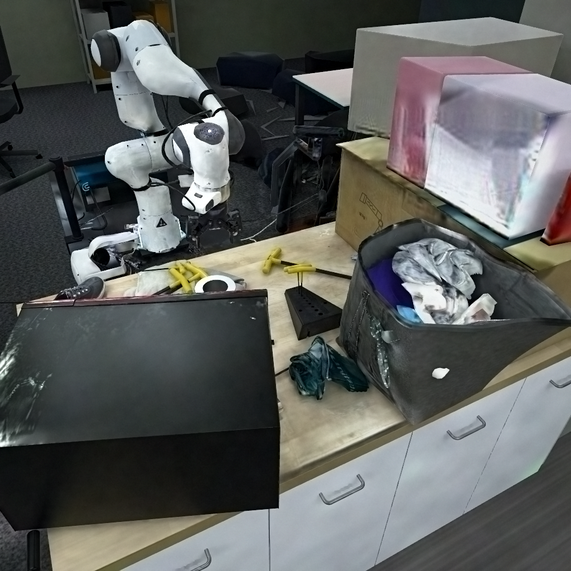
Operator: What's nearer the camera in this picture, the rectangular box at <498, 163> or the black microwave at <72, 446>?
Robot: black microwave
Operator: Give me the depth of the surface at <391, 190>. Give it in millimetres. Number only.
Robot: 1364
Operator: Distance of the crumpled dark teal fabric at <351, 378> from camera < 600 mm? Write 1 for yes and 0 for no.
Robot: 0
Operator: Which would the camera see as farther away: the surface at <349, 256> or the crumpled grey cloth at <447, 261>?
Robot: surface at <349, 256>
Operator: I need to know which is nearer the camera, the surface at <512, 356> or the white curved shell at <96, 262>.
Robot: surface at <512, 356>
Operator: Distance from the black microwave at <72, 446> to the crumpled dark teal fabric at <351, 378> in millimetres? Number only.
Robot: 632
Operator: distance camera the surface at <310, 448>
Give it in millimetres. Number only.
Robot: 1052
